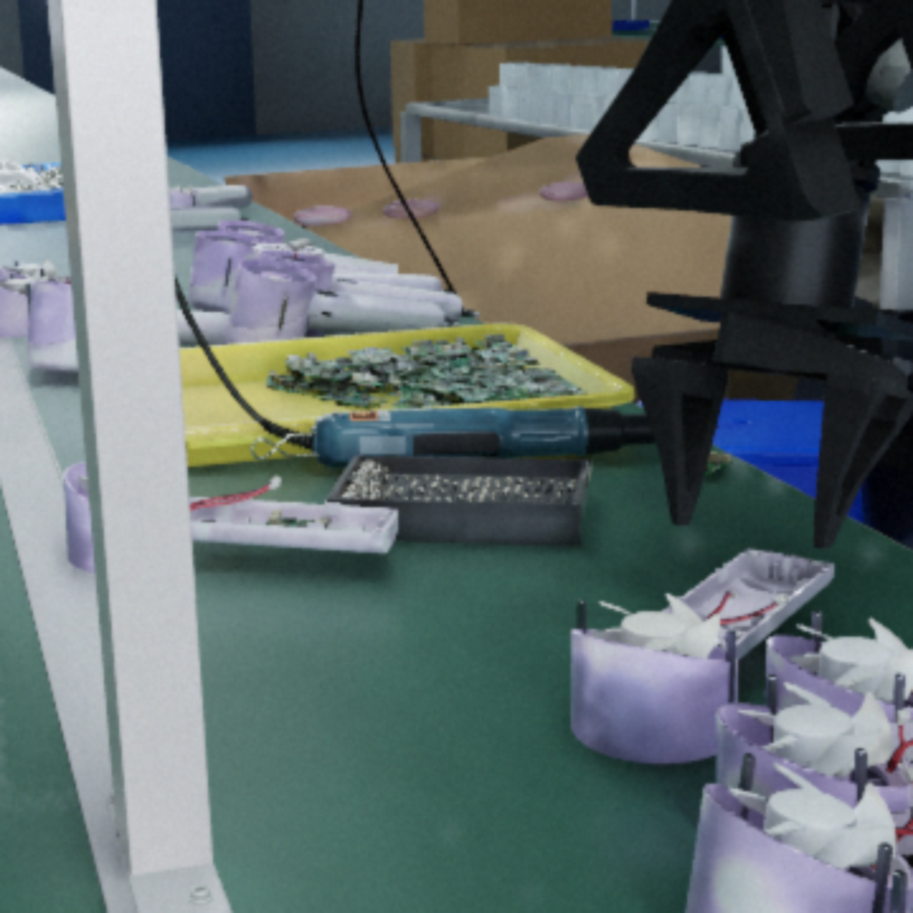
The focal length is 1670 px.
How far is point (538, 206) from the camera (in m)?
2.346
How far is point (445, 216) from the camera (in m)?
2.314
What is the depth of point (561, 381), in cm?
114.2
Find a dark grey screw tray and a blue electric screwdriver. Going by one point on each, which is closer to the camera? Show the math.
Dark grey screw tray: pixel (462, 513), depth ≈ 88.0 cm
Blue electric screwdriver: pixel (336, 432), depth ≈ 100.4 cm
Compare the depths: 88.0 < 100.4
Closer: dark grey screw tray
